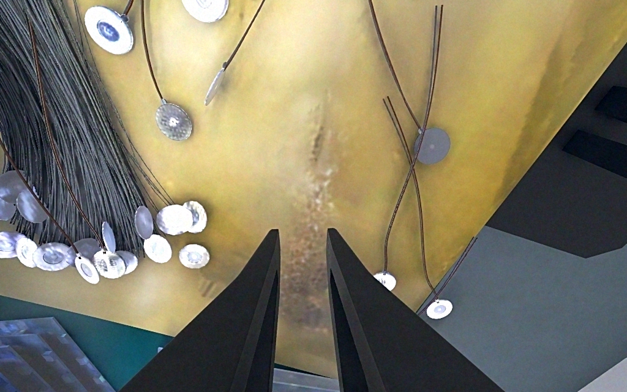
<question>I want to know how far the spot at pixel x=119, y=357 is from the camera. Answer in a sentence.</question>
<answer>The distance between the lens and the spot at pixel x=119, y=357 is 20.8 cm.</answer>
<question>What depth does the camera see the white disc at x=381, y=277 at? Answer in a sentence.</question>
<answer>The depth of the white disc at x=381, y=277 is 16.0 cm.</answer>
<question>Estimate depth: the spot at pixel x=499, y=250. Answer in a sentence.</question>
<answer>Relative to the camera, the spot at pixel x=499, y=250 sits at a depth of 106.7 cm.</answer>
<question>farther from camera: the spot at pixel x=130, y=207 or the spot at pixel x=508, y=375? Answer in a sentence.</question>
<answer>Of the spot at pixel x=130, y=207 and the spot at pixel x=508, y=375, the more distant from the viewpoint is the spot at pixel x=508, y=375.</answer>
